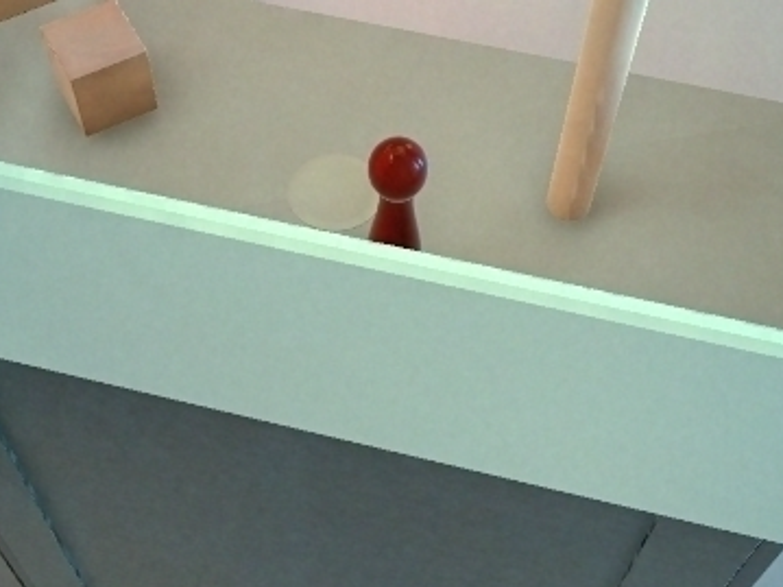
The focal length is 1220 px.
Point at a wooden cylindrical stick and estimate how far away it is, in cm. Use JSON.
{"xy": [620, 33], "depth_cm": 34.3}
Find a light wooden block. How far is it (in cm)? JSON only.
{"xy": [114, 88], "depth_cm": 42.7}
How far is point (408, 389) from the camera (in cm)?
35.2
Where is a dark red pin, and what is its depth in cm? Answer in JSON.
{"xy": [400, 156], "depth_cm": 34.2}
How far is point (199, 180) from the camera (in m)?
0.430
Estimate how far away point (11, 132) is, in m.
0.441
